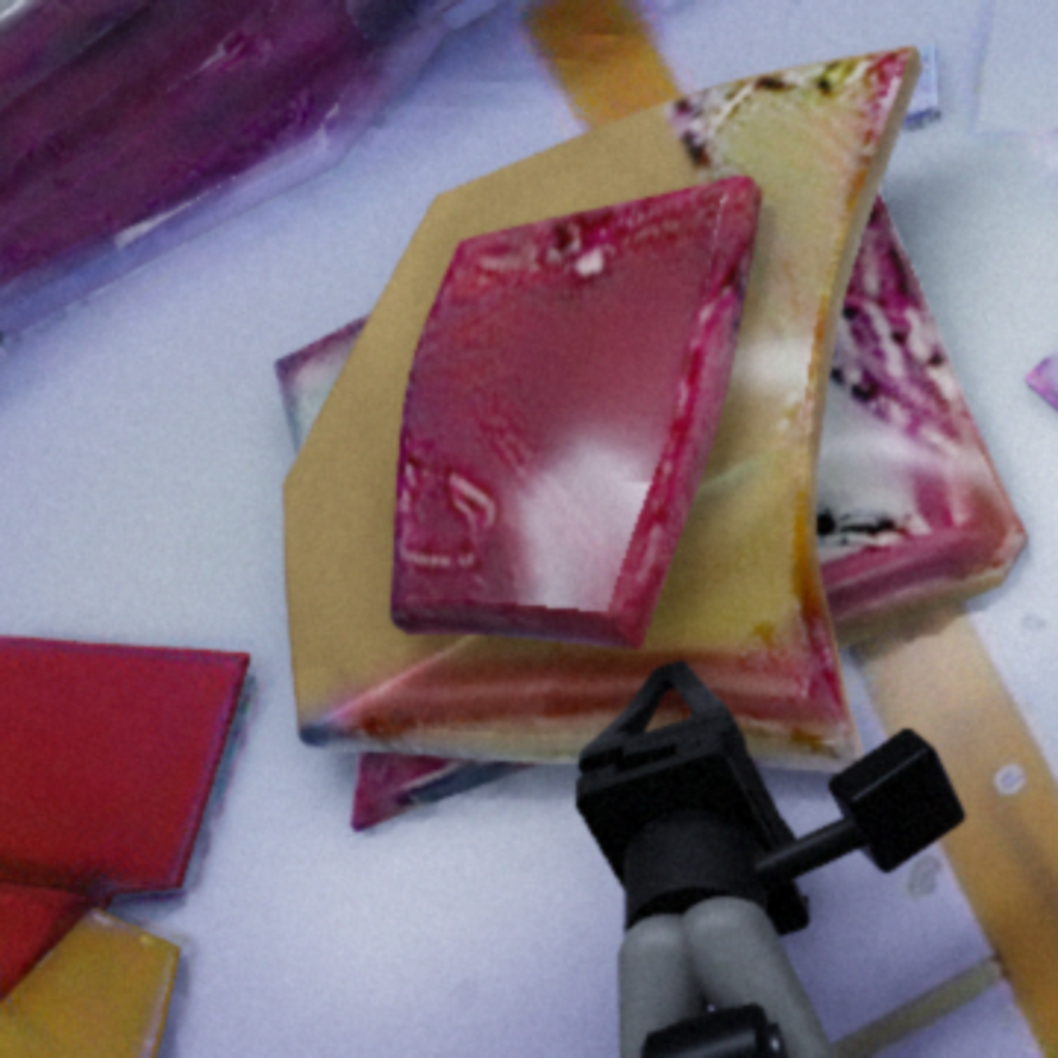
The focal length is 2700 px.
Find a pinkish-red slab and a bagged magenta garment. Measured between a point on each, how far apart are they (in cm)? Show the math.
Pinkish-red slab: pixel (627, 310), depth: about 119.7 cm
Bagged magenta garment: pixel (236, 180), depth: about 146.2 cm
Gap in the image plane: about 21.9 cm
Depth gap = 146.2 - 119.7 = 26.5 cm
Distance = sqrt(gap in the image plane^2 + depth gap^2) = sqrt(21.9^2 + 26.5^2) = 34.4 cm
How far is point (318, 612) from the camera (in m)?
1.263
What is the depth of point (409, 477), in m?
1.219
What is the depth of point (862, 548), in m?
1.186
